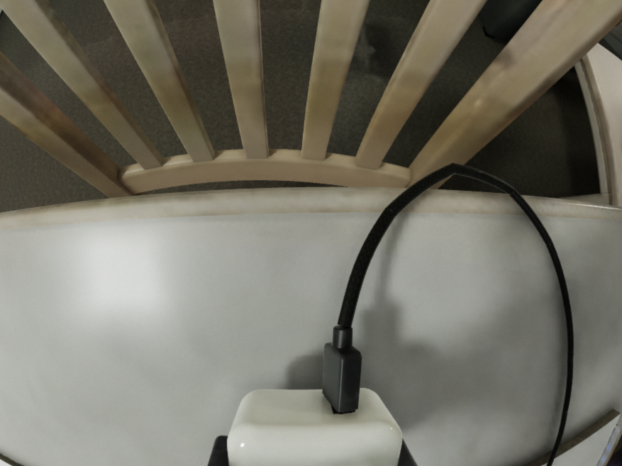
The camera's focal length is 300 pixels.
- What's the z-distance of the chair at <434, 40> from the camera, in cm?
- about 13.5 centimetres
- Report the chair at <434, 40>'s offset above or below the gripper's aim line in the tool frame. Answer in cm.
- up: 18.9 centimetres
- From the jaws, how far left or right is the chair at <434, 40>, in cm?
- right: 8.1 centimetres
